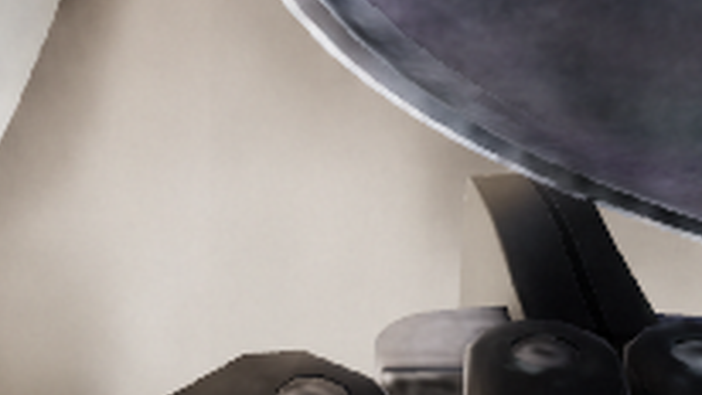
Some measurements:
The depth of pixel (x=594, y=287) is 14 centimeters.
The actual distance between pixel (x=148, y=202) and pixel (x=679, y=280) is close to 6 centimeters.
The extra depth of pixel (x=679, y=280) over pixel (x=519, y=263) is 4 centimeters.
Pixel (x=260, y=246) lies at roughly 18 centimeters from the camera.
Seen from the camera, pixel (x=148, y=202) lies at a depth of 18 centimeters.
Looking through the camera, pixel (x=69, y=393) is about 19 centimeters away.
